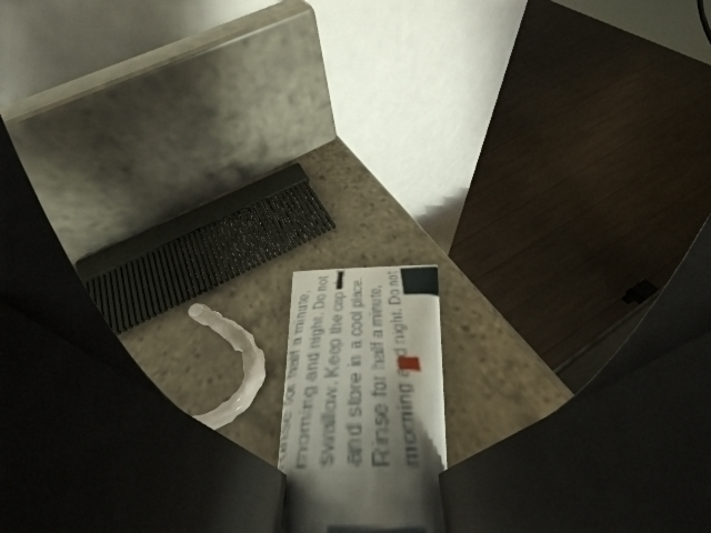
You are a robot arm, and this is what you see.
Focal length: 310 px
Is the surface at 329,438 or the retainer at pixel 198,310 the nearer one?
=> The surface at 329,438 is the nearer one.
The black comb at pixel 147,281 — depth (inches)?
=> 6.8 inches.
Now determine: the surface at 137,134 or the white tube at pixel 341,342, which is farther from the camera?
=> the surface at 137,134
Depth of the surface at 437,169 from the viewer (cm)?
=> Somewhere near 34.8 centimetres.
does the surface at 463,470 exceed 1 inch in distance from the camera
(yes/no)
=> yes
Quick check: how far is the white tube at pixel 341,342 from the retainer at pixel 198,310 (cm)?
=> My estimate is 9.1 centimetres.
